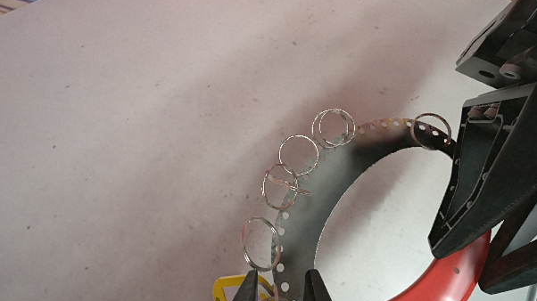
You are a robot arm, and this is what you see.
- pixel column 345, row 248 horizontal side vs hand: right
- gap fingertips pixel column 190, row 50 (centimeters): 31
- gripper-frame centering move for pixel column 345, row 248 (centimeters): 5 to the right, then 6 down
